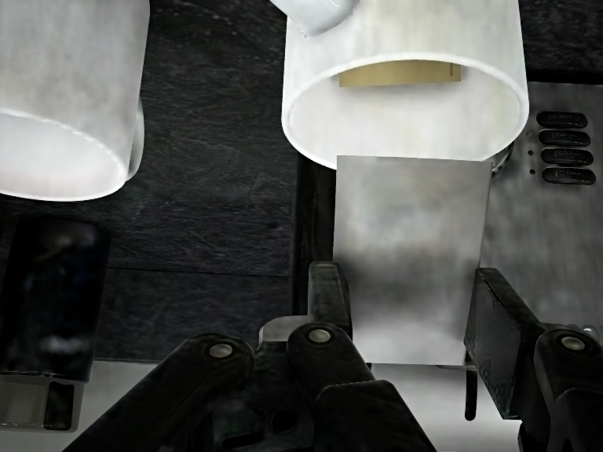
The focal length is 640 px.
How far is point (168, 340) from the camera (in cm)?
66.4
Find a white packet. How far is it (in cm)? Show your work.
Pixel: (397, 249)
Endpoints: (332, 257), (479, 263)
Span in the image = √((479 - 332)² + (263 - 257)²) = 147 px
Real span ≈ 3.7 cm
Distance from the camera = focal length × real span / span in the image = 640 × 3.7 / 147 = 16.1 cm
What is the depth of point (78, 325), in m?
0.532
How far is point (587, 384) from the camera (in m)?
0.110
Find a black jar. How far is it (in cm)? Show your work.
Pixel: (31, 293)
Endpoints: (30, 432), (63, 217)
Span in the image = √((63 - 30)² + (432 - 217)²) = 218 px
Real span ≈ 17.6 cm
Distance from the camera = focal length × real span / span in the image = 640 × 17.6 / 218 = 51.7 cm
